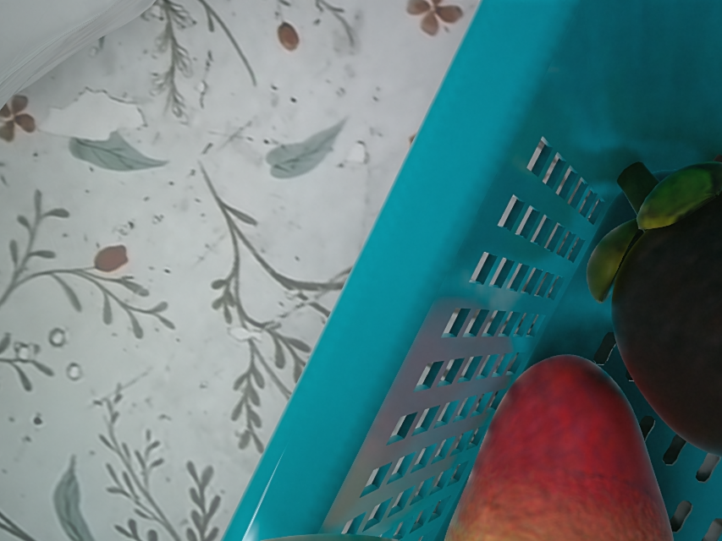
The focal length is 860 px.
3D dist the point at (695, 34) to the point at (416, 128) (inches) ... 4
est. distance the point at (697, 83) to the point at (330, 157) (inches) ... 4
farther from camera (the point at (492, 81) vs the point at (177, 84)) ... point at (177, 84)
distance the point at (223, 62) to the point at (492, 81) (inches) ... 5
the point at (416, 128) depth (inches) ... 9
